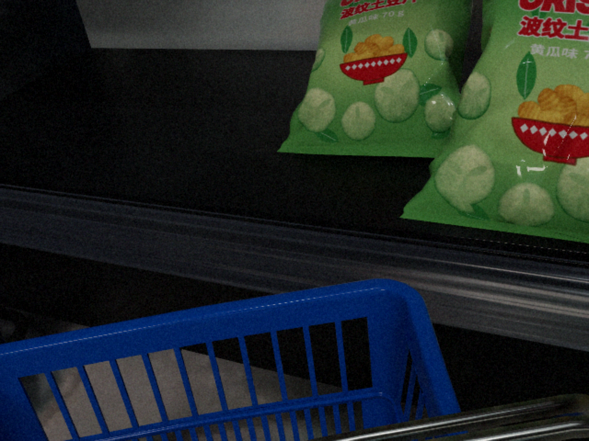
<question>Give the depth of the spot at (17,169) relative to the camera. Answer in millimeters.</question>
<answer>550 millimeters</answer>
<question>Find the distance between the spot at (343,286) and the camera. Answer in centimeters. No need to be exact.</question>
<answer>38 centimeters</answer>
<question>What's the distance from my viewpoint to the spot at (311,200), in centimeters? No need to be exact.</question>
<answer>44 centimeters</answer>
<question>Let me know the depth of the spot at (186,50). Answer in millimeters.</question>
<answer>761 millimeters</answer>
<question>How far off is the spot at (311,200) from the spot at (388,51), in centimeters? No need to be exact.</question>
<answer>13 centimeters</answer>
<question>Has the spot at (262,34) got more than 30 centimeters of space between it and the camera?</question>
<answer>yes</answer>
